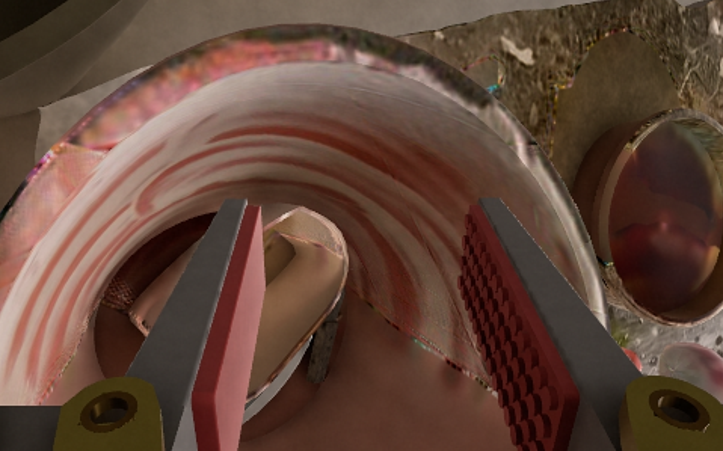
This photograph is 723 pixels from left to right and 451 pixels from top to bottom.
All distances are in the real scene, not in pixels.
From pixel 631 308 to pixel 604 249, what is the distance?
2.44 inches

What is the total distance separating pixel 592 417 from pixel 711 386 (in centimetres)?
13.3

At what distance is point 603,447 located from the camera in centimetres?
7.0

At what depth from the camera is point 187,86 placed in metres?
0.192

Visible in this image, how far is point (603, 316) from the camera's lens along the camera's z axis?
0.277 metres

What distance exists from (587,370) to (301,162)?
0.736 feet

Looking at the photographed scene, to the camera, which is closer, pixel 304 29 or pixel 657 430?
pixel 657 430

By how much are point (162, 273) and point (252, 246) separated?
245mm

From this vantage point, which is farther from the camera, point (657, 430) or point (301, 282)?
point (301, 282)

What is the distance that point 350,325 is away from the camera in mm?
395

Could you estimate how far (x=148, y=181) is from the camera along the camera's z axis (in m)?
0.238

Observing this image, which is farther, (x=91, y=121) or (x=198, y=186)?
(x=198, y=186)

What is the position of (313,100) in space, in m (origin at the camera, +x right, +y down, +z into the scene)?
(-0.020, -0.053, 0.242)

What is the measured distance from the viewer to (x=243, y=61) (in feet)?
0.661

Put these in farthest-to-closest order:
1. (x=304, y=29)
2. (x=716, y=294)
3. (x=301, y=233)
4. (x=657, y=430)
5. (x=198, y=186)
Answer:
1. (x=716, y=294)
2. (x=301, y=233)
3. (x=198, y=186)
4. (x=304, y=29)
5. (x=657, y=430)

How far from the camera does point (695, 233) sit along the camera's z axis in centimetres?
56.5

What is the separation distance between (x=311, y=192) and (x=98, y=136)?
0.498ft

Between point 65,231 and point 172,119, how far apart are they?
2.12 inches

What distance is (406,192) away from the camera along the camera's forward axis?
0.982 ft

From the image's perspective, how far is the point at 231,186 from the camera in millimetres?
295

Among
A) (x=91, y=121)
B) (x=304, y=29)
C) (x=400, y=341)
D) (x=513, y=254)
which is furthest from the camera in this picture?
(x=400, y=341)

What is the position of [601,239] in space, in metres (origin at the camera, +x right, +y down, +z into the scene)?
(0.195, 0.011, 0.486)

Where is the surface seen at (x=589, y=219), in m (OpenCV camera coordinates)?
(0.190, -0.005, 0.498)
